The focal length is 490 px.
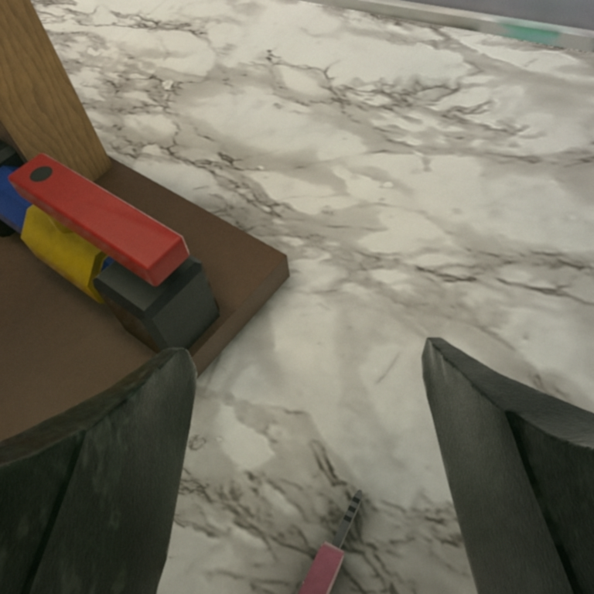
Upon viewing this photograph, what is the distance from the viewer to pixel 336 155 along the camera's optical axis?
31.3 cm

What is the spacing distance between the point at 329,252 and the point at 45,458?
8.12 inches

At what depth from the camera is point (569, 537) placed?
0.071 meters

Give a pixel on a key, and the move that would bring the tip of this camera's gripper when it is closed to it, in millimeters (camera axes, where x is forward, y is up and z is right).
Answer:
(322, 567), offset (21, -79, 6)

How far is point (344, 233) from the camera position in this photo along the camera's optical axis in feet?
0.909

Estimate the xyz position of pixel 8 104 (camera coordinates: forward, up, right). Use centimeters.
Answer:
(22.7, 8.9, -13.3)

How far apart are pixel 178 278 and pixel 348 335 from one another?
3.55 inches

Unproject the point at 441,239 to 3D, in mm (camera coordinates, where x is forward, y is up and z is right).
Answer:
(270, 32, 79)

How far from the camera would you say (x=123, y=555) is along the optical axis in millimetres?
104

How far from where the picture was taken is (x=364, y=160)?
0.309 metres

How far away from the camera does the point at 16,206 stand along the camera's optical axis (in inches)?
9.08

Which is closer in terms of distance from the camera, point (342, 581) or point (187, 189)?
point (342, 581)

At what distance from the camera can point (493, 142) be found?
12.17 inches

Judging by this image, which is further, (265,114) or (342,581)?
(265,114)

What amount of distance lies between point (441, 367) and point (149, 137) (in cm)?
27.9

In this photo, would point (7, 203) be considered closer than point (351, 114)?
Yes

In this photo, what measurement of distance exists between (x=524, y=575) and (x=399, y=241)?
20.2 centimetres

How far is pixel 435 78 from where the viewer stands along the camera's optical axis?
1.147 feet
